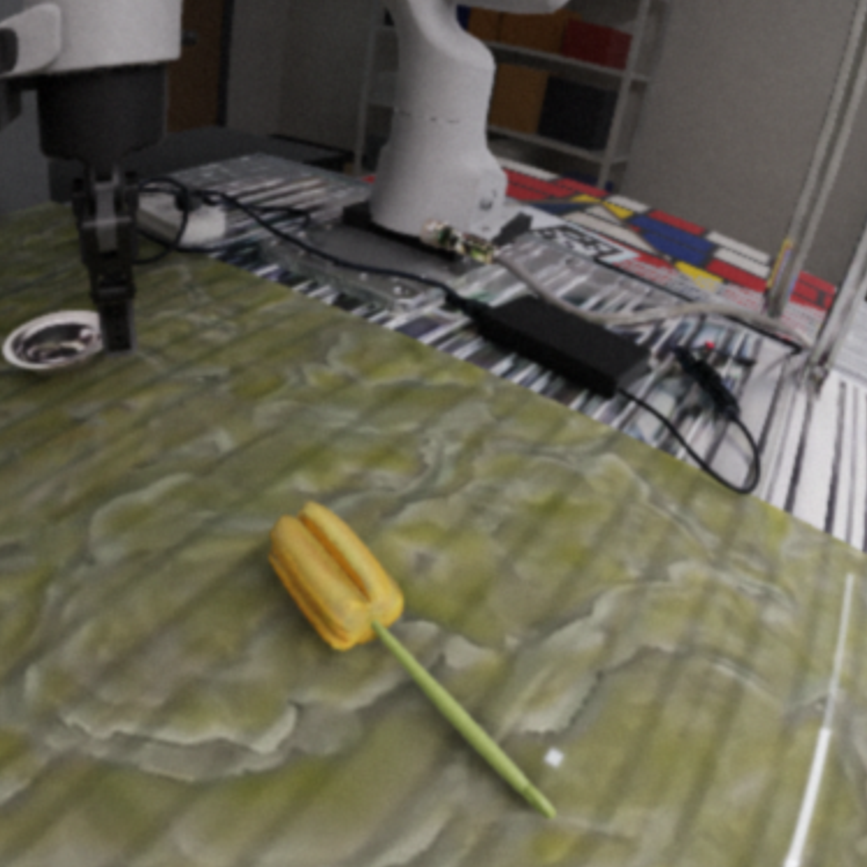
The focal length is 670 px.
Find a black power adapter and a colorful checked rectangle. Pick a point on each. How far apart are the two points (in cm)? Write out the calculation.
Black power adapter: pixel (511, 321), depth ≈ 62.7 cm
Colorful checked rectangle: pixel (617, 214), depth ≈ 149.4 cm
Offset in the image plane ≈ 60.5 cm
Depth offset = 149.4 − 62.7 = 86.7 cm
Distance = √(offset in the image plane² + depth offset²) = √(60.5² + 86.7²) = 105.7 cm
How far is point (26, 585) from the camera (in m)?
0.335
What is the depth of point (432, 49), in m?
0.622
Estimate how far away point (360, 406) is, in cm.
52.0
